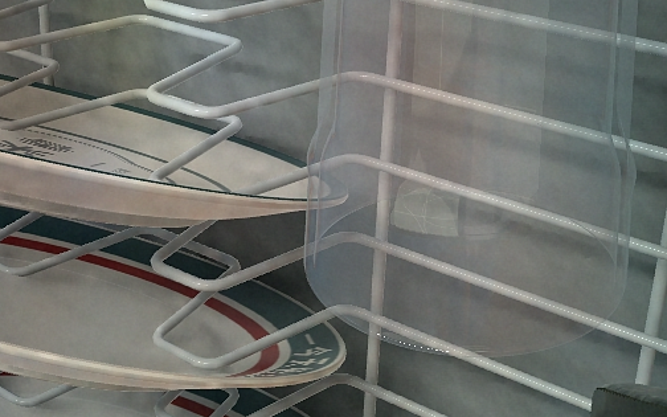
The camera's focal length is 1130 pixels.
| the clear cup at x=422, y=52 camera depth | 21.5 centimeters |
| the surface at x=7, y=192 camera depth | 26.7 centimeters |
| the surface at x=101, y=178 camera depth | 23.7 centimeters |
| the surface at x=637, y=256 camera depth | 31.7 centimeters |
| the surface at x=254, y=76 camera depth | 37.8 centimeters |
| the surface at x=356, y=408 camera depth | 40.1 centimeters |
